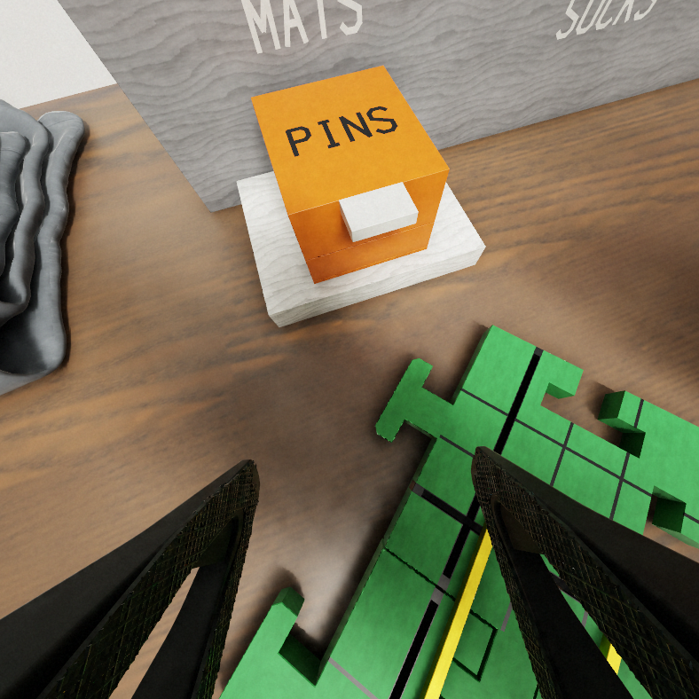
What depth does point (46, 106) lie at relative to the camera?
0.281 m

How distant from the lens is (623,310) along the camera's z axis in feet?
0.549

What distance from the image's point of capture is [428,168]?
117 mm

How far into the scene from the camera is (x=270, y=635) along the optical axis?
12.9 centimetres

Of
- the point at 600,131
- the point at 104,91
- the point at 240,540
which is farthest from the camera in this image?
the point at 104,91

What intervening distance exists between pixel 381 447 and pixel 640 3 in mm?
341

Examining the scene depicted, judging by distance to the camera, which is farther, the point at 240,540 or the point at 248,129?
the point at 248,129

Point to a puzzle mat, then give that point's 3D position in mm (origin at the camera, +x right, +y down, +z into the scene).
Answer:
(376, 656), at (13, 126, 123)

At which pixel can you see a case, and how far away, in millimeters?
(382, 207), 113 millimeters

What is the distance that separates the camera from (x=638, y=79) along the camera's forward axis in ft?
0.677

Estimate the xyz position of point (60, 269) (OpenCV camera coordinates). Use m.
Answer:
(-0.205, -0.061, 0.209)

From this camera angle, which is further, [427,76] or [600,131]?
[600,131]

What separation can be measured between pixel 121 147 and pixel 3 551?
0.305m

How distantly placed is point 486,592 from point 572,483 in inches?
2.55

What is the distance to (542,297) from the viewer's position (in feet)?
0.574

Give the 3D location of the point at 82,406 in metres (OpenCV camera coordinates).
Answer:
(-0.161, 0.032, 0.184)

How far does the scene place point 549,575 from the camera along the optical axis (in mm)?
65

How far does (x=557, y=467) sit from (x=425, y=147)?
0.555ft

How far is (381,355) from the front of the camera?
0.174 meters
